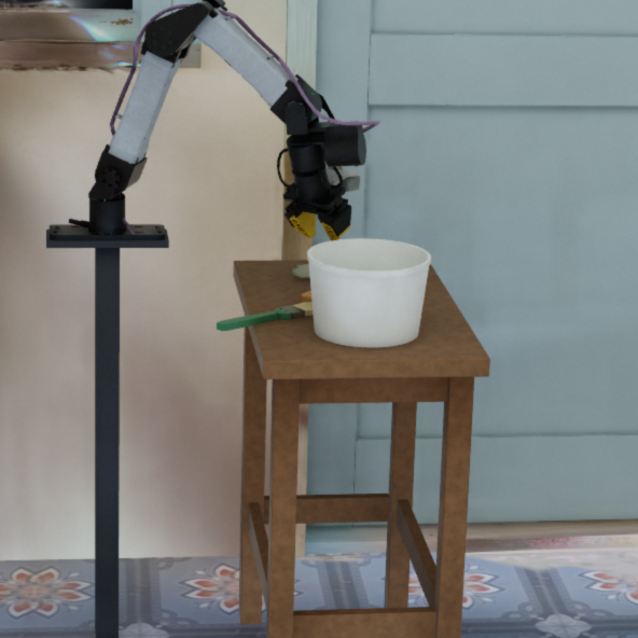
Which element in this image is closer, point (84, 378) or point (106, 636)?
point (106, 636)

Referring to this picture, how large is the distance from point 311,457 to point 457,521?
93.3 centimetres

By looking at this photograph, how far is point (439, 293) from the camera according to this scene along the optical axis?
11.925 feet

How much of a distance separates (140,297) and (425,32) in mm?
762

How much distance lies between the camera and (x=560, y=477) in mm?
4380

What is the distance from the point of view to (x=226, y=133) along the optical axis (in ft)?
13.256

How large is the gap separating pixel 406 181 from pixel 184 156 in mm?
451

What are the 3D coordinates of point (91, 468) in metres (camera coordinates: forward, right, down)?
(4.186, -0.455, 0.298)

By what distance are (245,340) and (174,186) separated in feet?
1.367

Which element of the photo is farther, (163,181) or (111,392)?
(163,181)

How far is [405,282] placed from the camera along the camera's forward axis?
130.28 inches

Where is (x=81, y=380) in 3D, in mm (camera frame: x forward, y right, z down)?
(4142, -470, 123)

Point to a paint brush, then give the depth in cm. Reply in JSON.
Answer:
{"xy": [285, 314], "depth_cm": 345.9}

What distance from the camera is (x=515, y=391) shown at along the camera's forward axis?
4.321m

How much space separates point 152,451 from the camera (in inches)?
165.01

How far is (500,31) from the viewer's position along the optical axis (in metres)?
4.090

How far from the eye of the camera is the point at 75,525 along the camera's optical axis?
13.816 feet

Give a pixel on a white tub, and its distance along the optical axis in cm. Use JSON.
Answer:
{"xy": [349, 309], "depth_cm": 331.3}

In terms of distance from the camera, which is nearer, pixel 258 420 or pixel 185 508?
pixel 258 420
